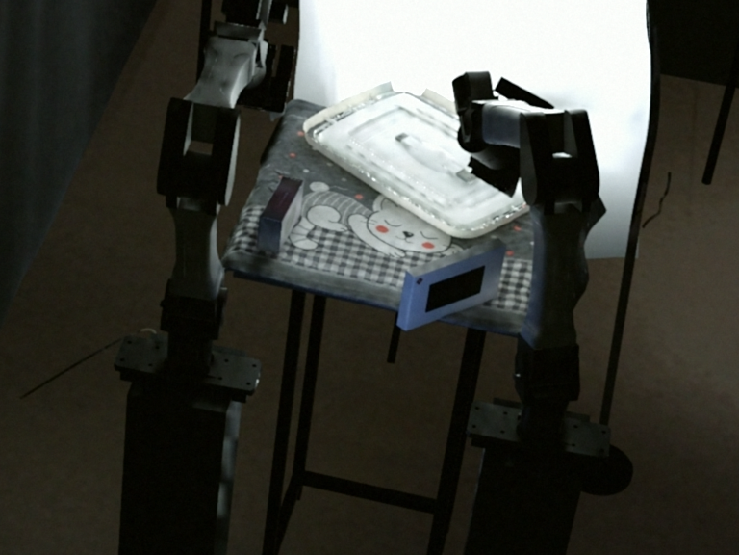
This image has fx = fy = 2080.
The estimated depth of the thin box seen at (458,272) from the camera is 3.0 m.
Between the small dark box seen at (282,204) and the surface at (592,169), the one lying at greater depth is the small dark box seen at (282,204).
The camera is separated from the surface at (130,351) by 2.9 m.
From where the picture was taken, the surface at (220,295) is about 2.9 m away.
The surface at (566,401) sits 2.8 m from the camera.
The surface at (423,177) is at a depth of 3.4 m.
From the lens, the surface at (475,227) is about 3.3 m away.
